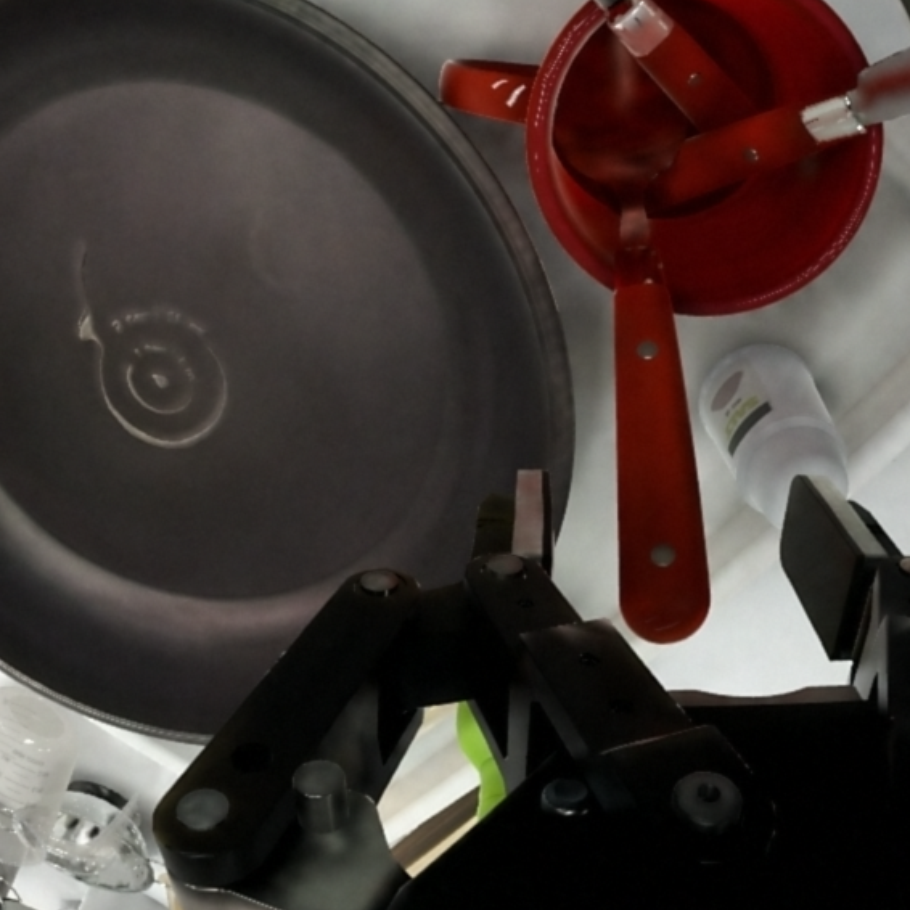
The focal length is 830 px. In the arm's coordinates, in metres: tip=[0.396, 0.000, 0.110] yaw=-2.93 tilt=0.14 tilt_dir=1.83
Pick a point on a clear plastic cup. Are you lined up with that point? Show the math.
Clear plastic cup: pixel (12, 740)
Spot straight below the gripper: (660, 478)
Gap right in the picture ≈ -0.297 m
Gap up in the picture ≈ -0.236 m
Picture right, in the arm's axes = (cos(yaw), sin(yaw)) = (cos(-2.93), sin(-2.93)) = (-0.978, -0.210)
Picture up, in the arm's axes = (-sin(yaw), cos(yaw)) = (0.210, -0.978)
Move = gap right × picture right + gap up × picture up = -0.297 × (-0.978, -0.210) + (-0.236) × (0.210, -0.978) = (0.241, 0.293) m
Target = tip + move = (0.396, 0.000) + (0.241, 0.293) = (0.637, 0.293) m
Length of the move = √(0.241² + 0.293²) = 0.379 m
Lined up (within 0.02 m)? 0.379 ≥ 0.02, so no
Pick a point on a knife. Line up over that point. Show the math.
Knife: pixel (902, 94)
Spot straight below the gripper: (660, 478)
Gap right in the picture ≈ 0.058 m
Gap up in the picture ≈ 0.086 m
Picture right, in the arm's axes = (cos(yaw), sin(yaw)) = (cos(-2.93), sin(-2.93)) = (-0.978, -0.210)
Picture up, in the arm's axes = (-sin(yaw), cos(yaw)) = (0.210, -0.978)
Move = gap right × picture right + gap up × picture up = 0.058 × (-0.978, -0.210) + 0.086 × (0.210, -0.978) = (-0.039, -0.096) m
Target = tip + move = (0.396, 0.000) + (-0.039, -0.096) = (0.357, -0.096) m
Length of the move = √((-0.039)² + (-0.096)²) = 0.104 m
Lined up already (within 0.02 m)? 0.104 ≥ 0.02, so no
